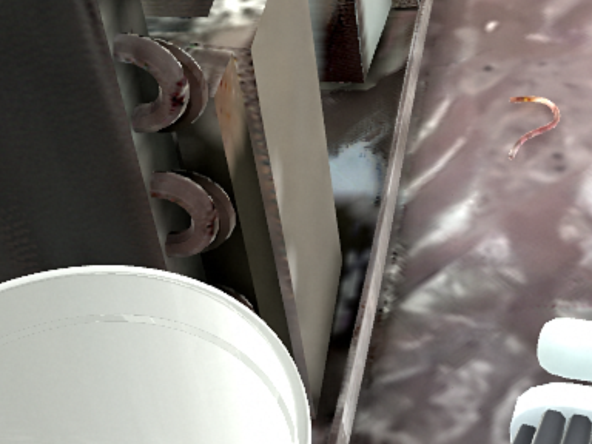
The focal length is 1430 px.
the spot at x=349, y=282 distance from lens ... 514 mm
depth reading for the spot at x=537, y=412 ... 398 mm
estimated depth of the spot at x=173, y=241 ... 368 mm
the spot at x=574, y=151 depth estimate ... 559 mm
measured depth of the spot at x=481, y=440 ... 462 mm
